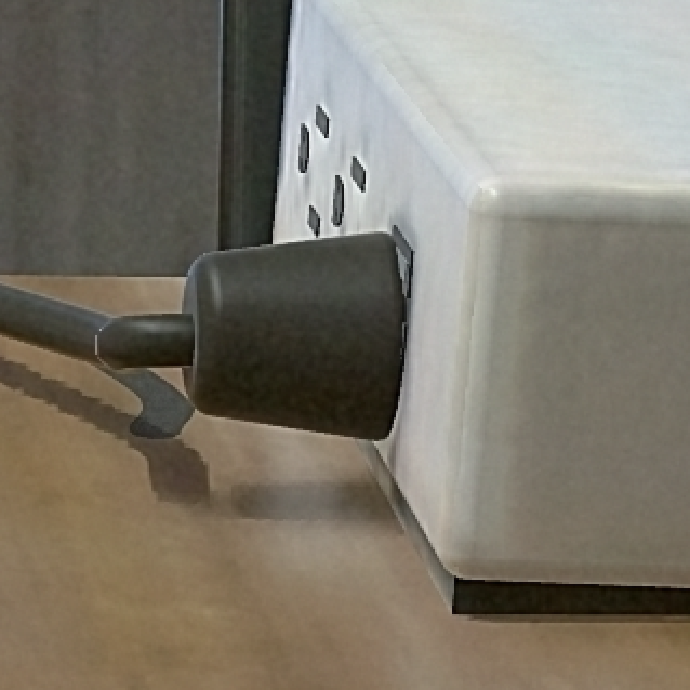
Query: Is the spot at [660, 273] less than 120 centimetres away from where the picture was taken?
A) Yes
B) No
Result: A
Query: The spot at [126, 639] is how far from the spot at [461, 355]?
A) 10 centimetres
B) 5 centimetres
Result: B
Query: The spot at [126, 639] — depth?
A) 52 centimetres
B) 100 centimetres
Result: A
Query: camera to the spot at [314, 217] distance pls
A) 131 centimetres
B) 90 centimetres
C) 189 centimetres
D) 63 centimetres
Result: D
